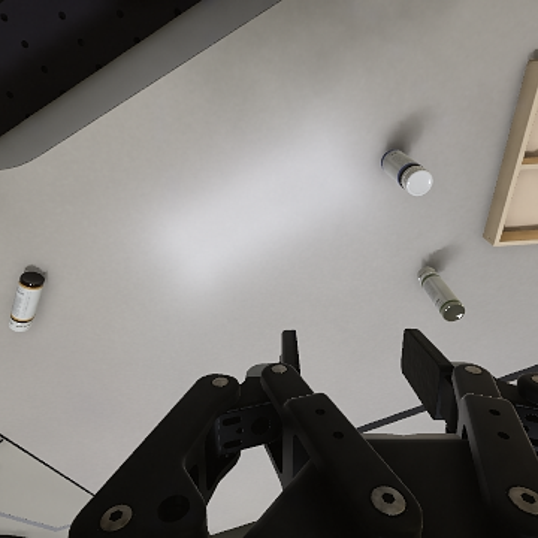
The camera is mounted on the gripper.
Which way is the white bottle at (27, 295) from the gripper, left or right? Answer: left
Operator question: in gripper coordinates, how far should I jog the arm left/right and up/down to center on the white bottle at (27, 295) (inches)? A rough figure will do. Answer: left: 13, down: 2
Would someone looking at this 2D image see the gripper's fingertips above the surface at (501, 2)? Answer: No.
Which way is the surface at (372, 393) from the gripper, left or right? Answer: right
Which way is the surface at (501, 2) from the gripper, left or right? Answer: right
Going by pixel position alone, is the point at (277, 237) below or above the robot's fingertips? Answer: Above.
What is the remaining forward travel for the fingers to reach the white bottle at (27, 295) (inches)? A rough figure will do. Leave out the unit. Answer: 9
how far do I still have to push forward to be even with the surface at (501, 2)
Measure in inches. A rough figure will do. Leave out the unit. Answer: 7
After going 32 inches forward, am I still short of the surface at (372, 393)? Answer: No.
